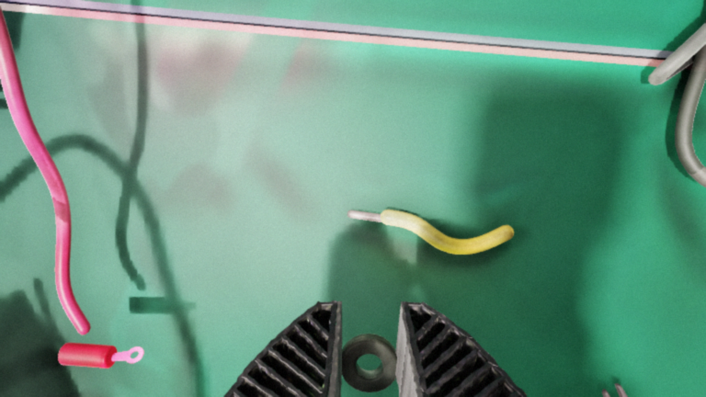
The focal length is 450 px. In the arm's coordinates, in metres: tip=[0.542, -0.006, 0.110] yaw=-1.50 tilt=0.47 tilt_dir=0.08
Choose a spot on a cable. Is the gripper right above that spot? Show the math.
Cable: pixel (685, 145)
Where the gripper would land: (365, 264)
Gap right in the picture: about 0.113 m
Gap up in the picture: about 0.048 m
Picture right, in the arm's axes = (cos(yaw), sin(yaw)) = (cos(-1.50), sin(-1.50)) = (0.071, -0.997)
Picture up, in the arm's axes = (-sin(yaw), cos(yaw)) = (0.997, 0.071)
Move = gap right * picture right + gap up * picture up = 0.113 * (0.071, -0.997) + 0.048 * (0.997, 0.071) = (0.056, -0.109) m
Target = tip + move = (0.542, -0.006) + (0.056, -0.109) = (0.598, -0.115) m
Distance to move = sqrt(0.056^2 + (-0.109)^2) = 0.123 m
Lined up (within 0.02 m)? 0.123 >= 0.02, so no
